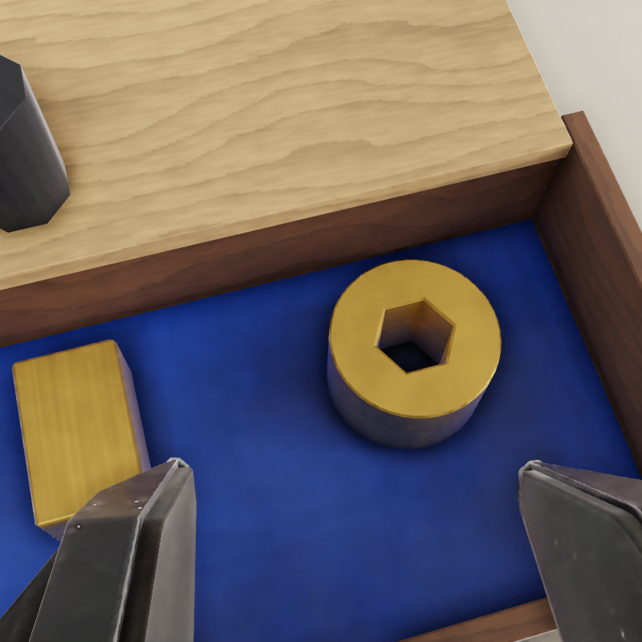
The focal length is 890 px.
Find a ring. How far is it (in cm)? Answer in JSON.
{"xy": [400, 399], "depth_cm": 13.0}
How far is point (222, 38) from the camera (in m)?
0.147
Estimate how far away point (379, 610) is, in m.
0.135
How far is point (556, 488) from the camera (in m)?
0.093
